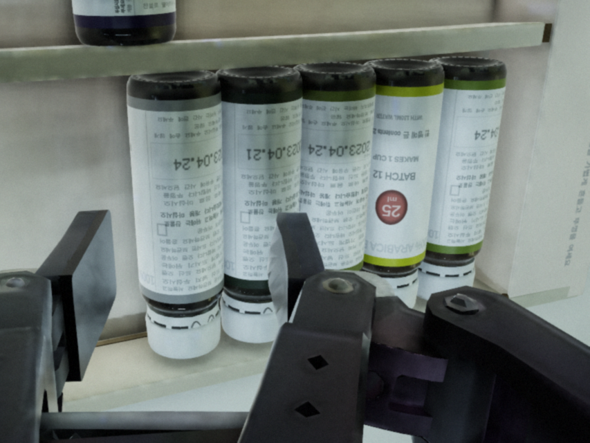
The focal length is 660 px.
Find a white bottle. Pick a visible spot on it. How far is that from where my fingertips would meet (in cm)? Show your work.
Where the fingertips would meet: pixel (190, 249), depth ≈ 15.2 cm
White bottle: pixel (194, 225), depth ≈ 17.0 cm
Ahead = object depth − fingertip depth = 17.0 − 15.2 = 1.8 cm
Right of the fingertips ≈ 0.0 cm
Down from the fingertips ≈ -0.5 cm
Total distance = √(ahead² + right² + down²) = √(1.8² + 0.0² + (-0.5)²) = 1.9 cm
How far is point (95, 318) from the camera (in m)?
0.134
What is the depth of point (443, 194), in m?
0.205
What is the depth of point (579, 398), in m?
0.076
